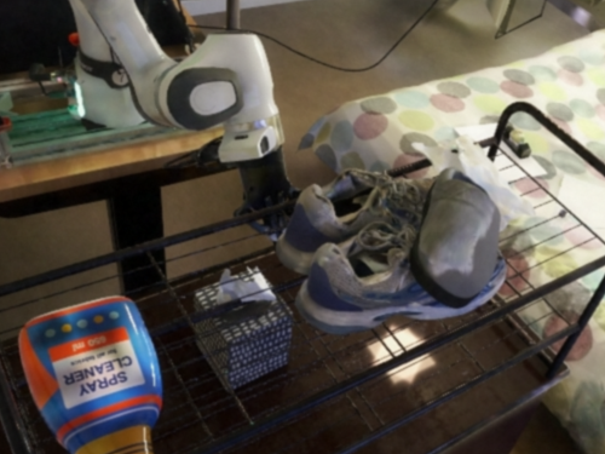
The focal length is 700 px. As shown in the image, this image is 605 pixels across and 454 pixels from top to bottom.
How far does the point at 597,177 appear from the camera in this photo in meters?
2.250

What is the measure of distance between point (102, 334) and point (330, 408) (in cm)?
50.1

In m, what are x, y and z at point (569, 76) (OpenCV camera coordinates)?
(1.064, -0.600, 2.721)

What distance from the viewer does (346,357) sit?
1.183 metres

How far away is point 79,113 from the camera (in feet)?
4.768

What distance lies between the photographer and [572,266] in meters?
1.906

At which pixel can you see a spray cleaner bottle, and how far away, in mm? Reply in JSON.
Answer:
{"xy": [101, 349], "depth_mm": 699}

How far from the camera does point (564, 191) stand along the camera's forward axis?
2150 millimetres

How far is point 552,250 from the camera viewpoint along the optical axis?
6.413 ft

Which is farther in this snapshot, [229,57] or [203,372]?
[203,372]

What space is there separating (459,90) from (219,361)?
5.846ft

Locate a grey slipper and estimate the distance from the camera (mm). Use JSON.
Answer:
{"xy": [454, 203], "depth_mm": 793}

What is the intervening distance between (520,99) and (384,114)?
0.560 meters

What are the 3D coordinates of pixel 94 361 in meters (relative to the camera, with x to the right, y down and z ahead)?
(-0.196, 0.128, 0.690)

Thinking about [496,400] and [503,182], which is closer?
[503,182]

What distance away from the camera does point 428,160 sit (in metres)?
1.072

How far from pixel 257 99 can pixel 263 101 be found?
11 millimetres

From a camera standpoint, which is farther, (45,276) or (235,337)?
(235,337)

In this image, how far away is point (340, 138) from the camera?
2.464 metres
